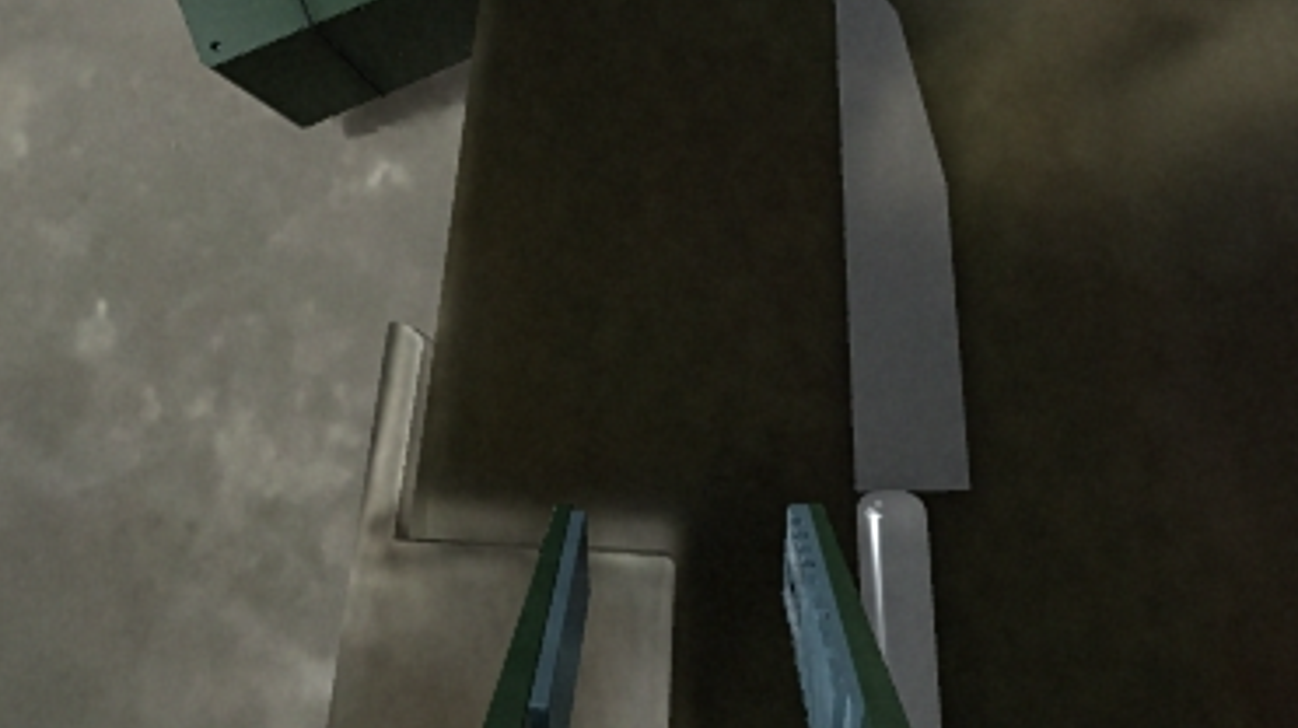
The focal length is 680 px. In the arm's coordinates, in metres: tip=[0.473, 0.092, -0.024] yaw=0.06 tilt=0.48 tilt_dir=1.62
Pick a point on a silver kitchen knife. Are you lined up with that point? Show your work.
Silver kitchen knife: pixel (897, 442)
Where the gripper would land: (684, 499)
Offset right in the image ~ 0.064 m
Offset up in the image ~ 0.018 m
Image right, in the arm's axes = (cos(yaw), sin(yaw)) = (cos(0.06), sin(0.06)) = (0.998, 0.060)
Image up, in the arm's axes = (-sin(yaw), cos(yaw)) = (-0.060, 0.998)
Move = offset right * image right + offset up * image up = 0.064 * (0.998, 0.060) + 0.018 * (-0.060, 0.998) = (0.063, 0.022) m
Goal = tip + move = (0.473, 0.092) + (0.063, 0.022) = (0.536, 0.114) m
Distance to move = sqrt(0.063**2 + 0.022**2) = 0.067 m
Lined up (within 0.02 m)? 0.067 >= 0.02, so no
